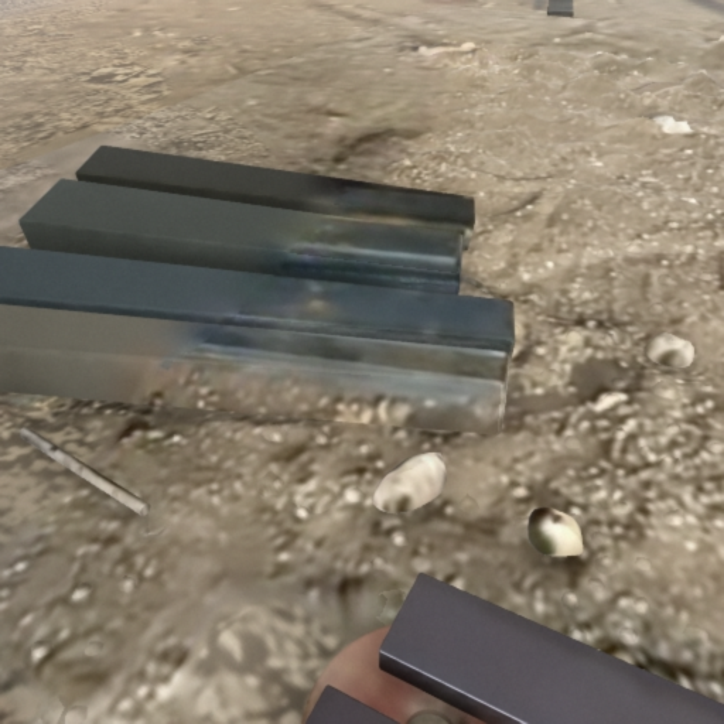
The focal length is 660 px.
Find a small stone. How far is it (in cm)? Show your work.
Location: (550, 533)
Edges: (527, 531), (581, 531)
Size in pixels = 581 − 527 = 54 px
Actual size ≈ 1.5 cm
Depth = focal length × actual size / size in pixels = 660 × 1.5 / 54 = 18.3 cm
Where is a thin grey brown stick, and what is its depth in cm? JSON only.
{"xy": [58, 454], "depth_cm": 21.8}
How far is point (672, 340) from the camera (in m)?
0.259
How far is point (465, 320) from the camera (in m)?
0.248
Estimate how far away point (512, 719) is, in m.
0.144
